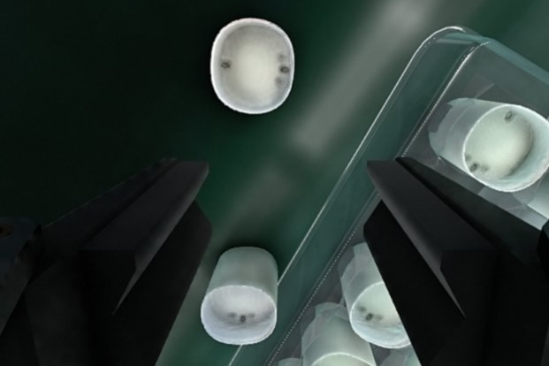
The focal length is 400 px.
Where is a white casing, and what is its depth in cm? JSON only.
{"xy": [268, 60], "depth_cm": 14.1}
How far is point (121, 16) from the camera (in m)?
0.159
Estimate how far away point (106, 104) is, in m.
0.169
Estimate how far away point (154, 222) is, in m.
0.064
